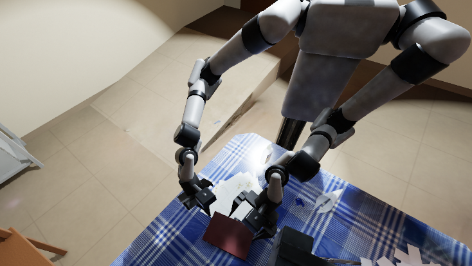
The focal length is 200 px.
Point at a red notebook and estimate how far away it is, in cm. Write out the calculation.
Location: (236, 232)
Edge pixels: (208, 224), (250, 245)
Size in pixels = sqrt((250 - 208)**2 + (245 - 224)**2) = 47 px
True size ~ 14.9 cm
Distance = focal length * true size / size in pixels = 200 * 14.9 / 47 = 63.4 cm
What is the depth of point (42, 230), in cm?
146.5
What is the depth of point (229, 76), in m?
2.151
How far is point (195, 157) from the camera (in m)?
0.572
